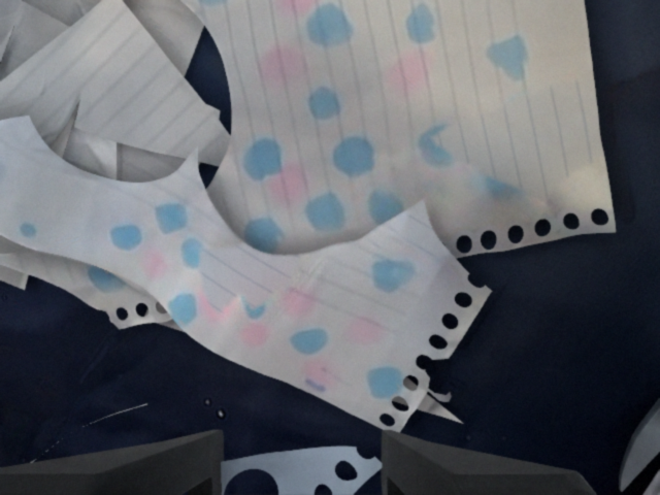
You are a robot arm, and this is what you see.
In three-dimensional space, how far apart are the pointed paper offcut at pixel 431,406 and the spotted white paper sheet at pixel 416,95?
a) 108 mm b) 236 mm c) 49 mm
a

In three-dimensional space, how far apart are the spot at pixel 37,275 and the spot at pixel 136,429?
a) 48 mm b) 69 mm
b

In three-dimensional space, how far apart are the spot at pixel 182,56 and the spot at pixel 30,289?
a) 207 mm b) 106 mm
b

In three-dimensional space, how far apart are the spot at pixel 195,483 and the spot at pixel 581,111?
a) 229 mm b) 151 mm
b

How far from the camera would you say the pointed paper offcut at pixel 431,406 is?
a) 197 mm b) 99 mm c) 393 mm d) 783 mm
a

How much farther into the scene does the spot at pixel 136,429 lie than the spotted white paper sheet at pixel 416,95?
a) 31 mm b) 59 mm
a

Is the spot at pixel 195,483 further away from the camera than the spot at pixel 470,416?
a) Yes b) No
b

